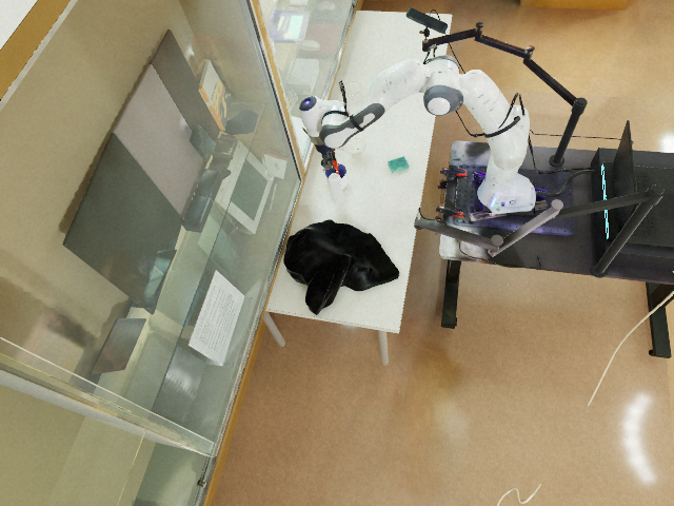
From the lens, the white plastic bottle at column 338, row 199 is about 2.2 metres away.
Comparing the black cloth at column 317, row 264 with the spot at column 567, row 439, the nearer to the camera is the black cloth at column 317, row 264.
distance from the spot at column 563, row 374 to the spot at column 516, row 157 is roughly 1.4 metres
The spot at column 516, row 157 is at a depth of 1.7 metres.
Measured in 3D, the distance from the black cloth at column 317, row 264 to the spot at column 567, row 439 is 1.5 metres.
